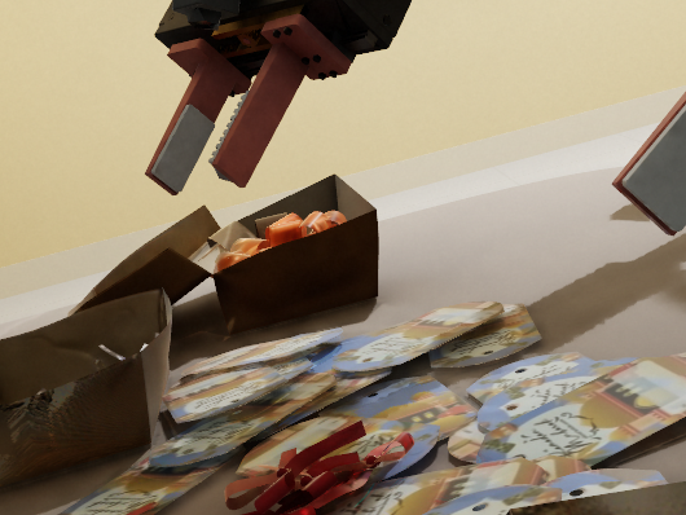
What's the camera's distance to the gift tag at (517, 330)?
672 millimetres.
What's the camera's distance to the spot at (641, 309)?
654 millimetres.
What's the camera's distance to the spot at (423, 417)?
580 millimetres.
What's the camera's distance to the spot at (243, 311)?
833 millimetres.
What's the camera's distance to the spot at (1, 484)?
656 millimetres.
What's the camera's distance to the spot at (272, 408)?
637 millimetres.
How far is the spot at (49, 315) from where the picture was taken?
1082 millimetres.
